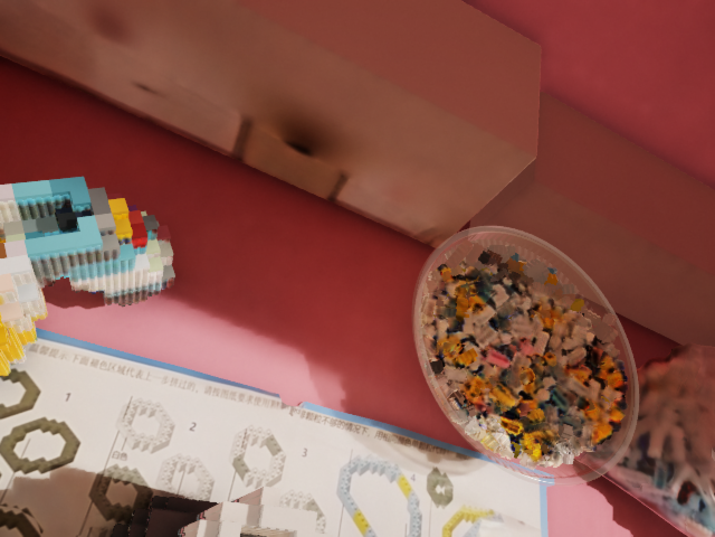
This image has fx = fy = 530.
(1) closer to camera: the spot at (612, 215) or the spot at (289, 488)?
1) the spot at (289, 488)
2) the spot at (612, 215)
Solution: 1
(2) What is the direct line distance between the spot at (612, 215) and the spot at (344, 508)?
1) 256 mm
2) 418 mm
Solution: 1
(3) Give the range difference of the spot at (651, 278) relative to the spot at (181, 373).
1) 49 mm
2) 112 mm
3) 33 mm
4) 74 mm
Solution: 2
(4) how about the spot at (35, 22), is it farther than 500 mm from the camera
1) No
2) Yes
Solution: 1
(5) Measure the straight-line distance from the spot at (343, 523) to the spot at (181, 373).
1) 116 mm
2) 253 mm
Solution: 1
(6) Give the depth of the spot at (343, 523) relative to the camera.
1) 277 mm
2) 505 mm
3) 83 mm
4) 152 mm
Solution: 1
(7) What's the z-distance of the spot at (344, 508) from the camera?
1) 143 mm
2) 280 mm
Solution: 2
